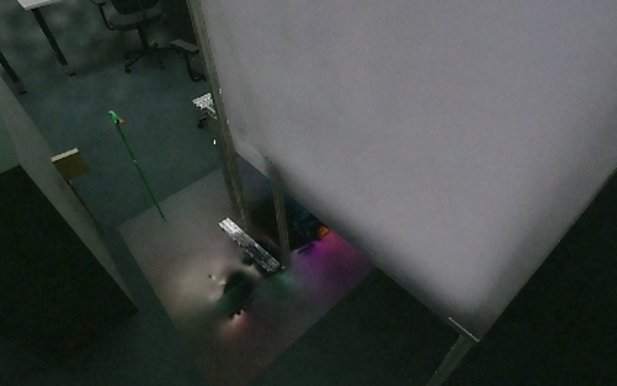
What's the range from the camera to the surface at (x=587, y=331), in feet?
The surface at (x=587, y=331) sits about 5.2 ft away.
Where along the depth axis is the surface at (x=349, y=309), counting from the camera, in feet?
About 5.3 ft from the camera.
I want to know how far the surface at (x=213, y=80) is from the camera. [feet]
The camera is 3.9 ft from the surface at (x=213, y=80).
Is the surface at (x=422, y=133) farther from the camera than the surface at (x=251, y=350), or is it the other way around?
The surface at (x=251, y=350) is the farther one.
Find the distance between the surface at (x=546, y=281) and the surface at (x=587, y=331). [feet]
I'd say 0.7 ft.
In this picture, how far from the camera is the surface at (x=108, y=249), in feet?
6.1 ft from the camera.
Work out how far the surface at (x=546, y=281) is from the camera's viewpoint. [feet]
It's 5.7 ft away.
